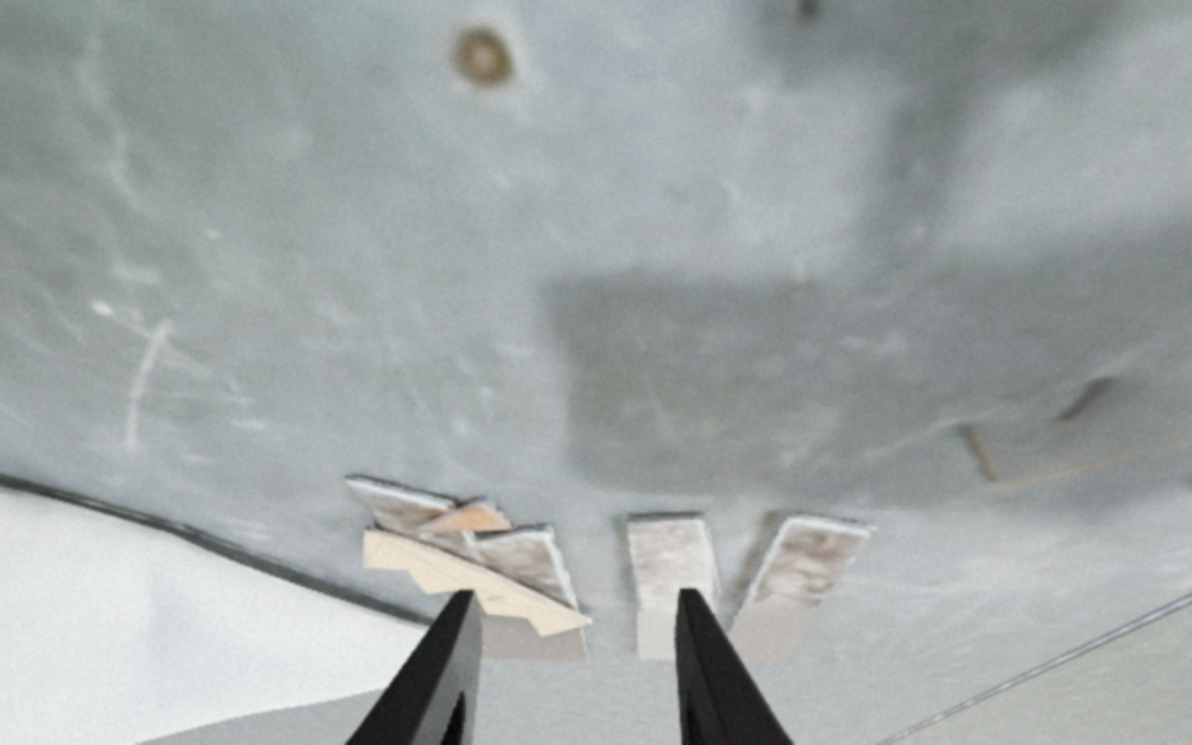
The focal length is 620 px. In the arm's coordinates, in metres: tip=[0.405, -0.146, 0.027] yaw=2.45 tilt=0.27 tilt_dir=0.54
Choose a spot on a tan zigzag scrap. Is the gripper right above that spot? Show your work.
Tan zigzag scrap: pixel (384, 548)
Going straight down, the gripper lands at: (601, 403)
Error right in the picture ≈ -0.068 m
Error up in the picture ≈ -0.070 m
Picture right, in the arm's axes = (cos(yaw), sin(yaw)) = (cos(2.45), sin(2.45)) = (-0.770, 0.638)
Picture up, in the arm's axes = (-sin(yaw), cos(yaw)) = (-0.638, -0.770)
Move = error right · picture right + error up · picture up = -0.068 · (-0.770, 0.638) + (-0.070) · (-0.638, -0.770) = (0.097, 0.011) m
Target = tip + move = (0.405, -0.146) + (0.097, 0.011) = (0.502, -0.135) m
Length of the move = √(0.097² + 0.011²) = 0.098 m
Lined up (within 0.02 m)? 0.098 ≥ 0.02, so no
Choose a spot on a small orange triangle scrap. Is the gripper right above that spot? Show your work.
Small orange triangle scrap: pixel (490, 520)
Going straight down, the gripper lands at: (601, 403)
Error right in the picture ≈ -0.032 m
Error up in the picture ≈ -0.052 m
Picture right, in the arm's axes = (cos(yaw), sin(yaw)) = (cos(2.45), sin(2.45)) = (-0.770, 0.638)
Picture up, in the arm's axes = (-sin(yaw), cos(yaw)) = (-0.638, -0.770)
Move = error right · picture right + error up · picture up = -0.032 · (-0.770, 0.638) + (-0.052) · (-0.638, -0.770) = (0.058, 0.020) m
Target = tip + move = (0.405, -0.146) + (0.058, 0.020) = (0.463, -0.126) m
Length of the move = √(0.058² + 0.020²) = 0.061 m
Lined up (within 0.02 m)? 0.061 ≥ 0.02, so no
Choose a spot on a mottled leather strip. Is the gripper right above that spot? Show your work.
Mottled leather strip: pixel (822, 542)
Going straight down, the gripper lands at: (601, 403)
Error right in the picture ≈ 0.061 m
Error up in the picture ≈ -0.051 m
Picture right, in the arm's axes = (cos(yaw), sin(yaw)) = (cos(2.45), sin(2.45)) = (-0.770, 0.638)
Picture up, in the arm's axes = (-sin(yaw), cos(yaw)) = (-0.638, -0.770)
Move = error right · picture right + error up · picture up = 0.061 · (-0.770, 0.638) + (-0.051) · (-0.638, -0.770) = (-0.014, 0.078) m
Target = tip + move = (0.405, -0.146) + (-0.014, 0.078) = (0.391, -0.068) m
Length of the move = √((-0.014)² + 0.078²) = 0.079 m
Lined up (within 0.02 m)? 0.079 ≥ 0.02, so no
